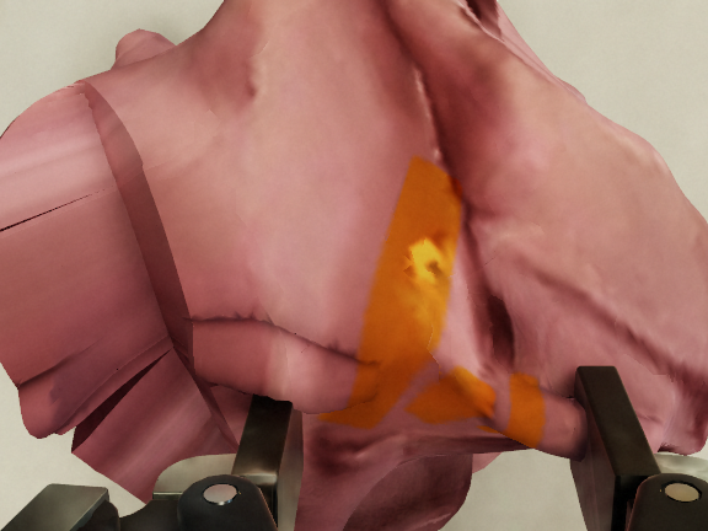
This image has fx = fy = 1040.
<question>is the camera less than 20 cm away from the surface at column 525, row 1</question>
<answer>no</answer>
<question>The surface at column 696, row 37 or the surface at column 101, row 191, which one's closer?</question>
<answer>Of the surface at column 101, row 191 and the surface at column 696, row 37, the one in front from the camera's view is the surface at column 101, row 191.</answer>
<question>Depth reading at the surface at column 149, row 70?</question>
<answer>The surface at column 149, row 70 appears at a camera distance of 21 cm.</answer>
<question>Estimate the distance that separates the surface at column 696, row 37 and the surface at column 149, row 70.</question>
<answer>The 3D distance between the surface at column 696, row 37 and the surface at column 149, row 70 comes to 16 cm.</answer>
